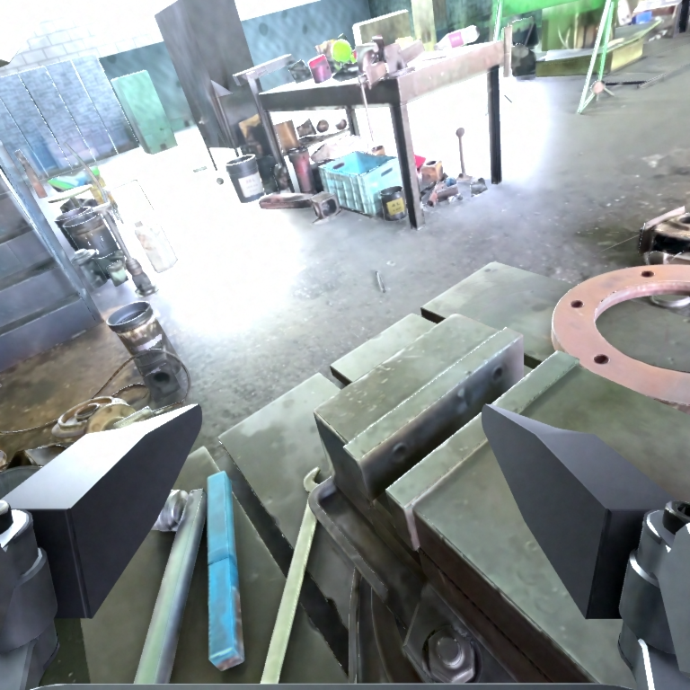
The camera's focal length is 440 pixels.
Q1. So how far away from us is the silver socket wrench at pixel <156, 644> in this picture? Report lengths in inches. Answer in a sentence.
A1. Relative to the camera, the silver socket wrench at pixel <156, 644> sits at a depth of 13.5 inches.

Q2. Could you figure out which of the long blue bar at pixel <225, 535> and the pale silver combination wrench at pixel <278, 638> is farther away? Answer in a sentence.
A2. Between the long blue bar at pixel <225, 535> and the pale silver combination wrench at pixel <278, 638>, the greater distance from the camera belongs to the long blue bar.

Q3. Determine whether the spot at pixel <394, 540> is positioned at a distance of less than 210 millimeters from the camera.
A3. no

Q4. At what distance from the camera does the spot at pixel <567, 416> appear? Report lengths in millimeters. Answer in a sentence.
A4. The spot at pixel <567, 416> appears at a camera distance of 262 millimeters.

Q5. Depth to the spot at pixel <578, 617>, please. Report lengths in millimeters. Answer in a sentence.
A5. In camera coordinates, the spot at pixel <578, 617> has a depth of 182 millimeters.

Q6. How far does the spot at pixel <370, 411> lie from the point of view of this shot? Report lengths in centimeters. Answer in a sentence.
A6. The spot at pixel <370, 411> sits 30.3 centimeters from the camera.

